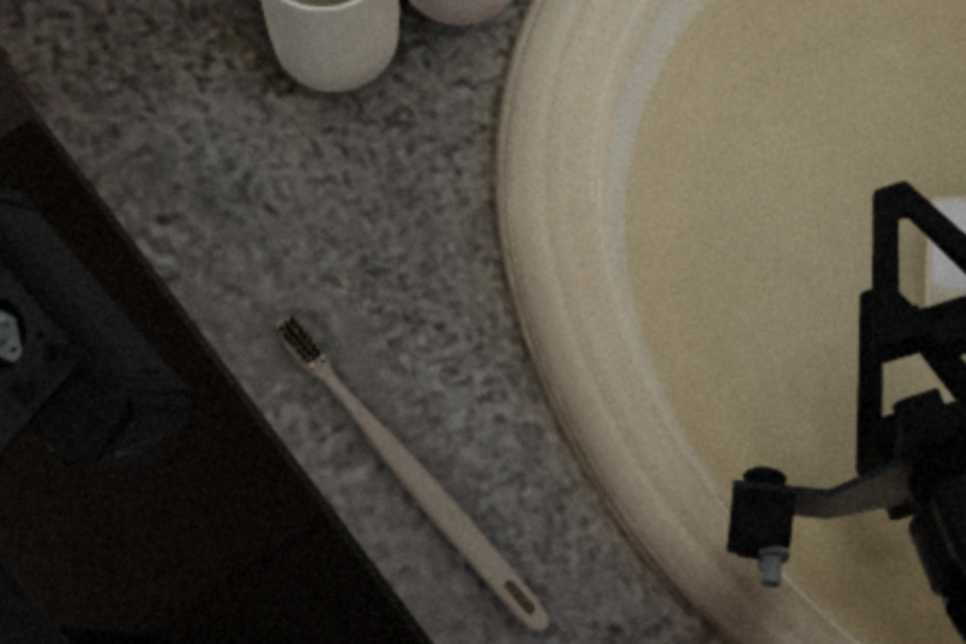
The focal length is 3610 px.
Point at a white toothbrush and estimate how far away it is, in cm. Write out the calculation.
Position in the image: (411, 479)
Edges: (279, 321), (545, 628)
Size in the image = √((545 − 279)² + (628 − 321)²) = 406 px
Real size ≈ 18.0 cm
Distance from the camera = focal length × real size ÷ size in the image = 3610 × 18.0 ÷ 406 = 160.0 cm
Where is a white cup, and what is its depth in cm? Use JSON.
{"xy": [315, 1], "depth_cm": 167.8}
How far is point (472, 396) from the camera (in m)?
1.59
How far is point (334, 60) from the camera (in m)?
1.62
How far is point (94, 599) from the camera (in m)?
2.39
